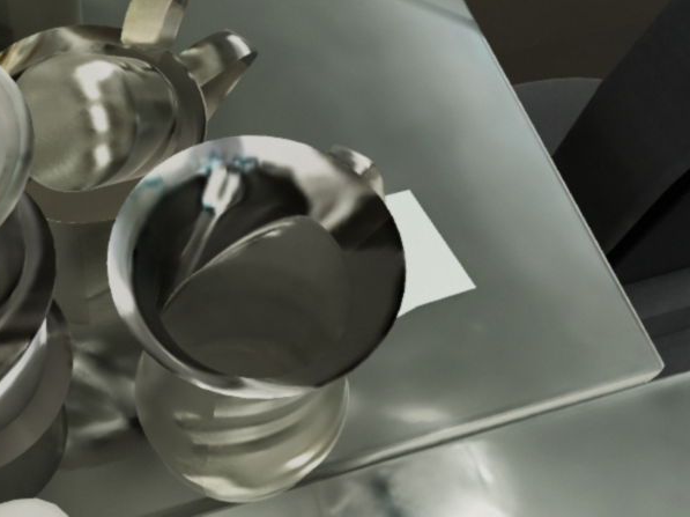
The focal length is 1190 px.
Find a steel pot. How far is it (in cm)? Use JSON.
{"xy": [311, 278], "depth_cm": 63.2}
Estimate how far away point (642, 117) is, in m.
1.075
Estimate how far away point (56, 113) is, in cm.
61.4
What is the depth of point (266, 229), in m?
0.618
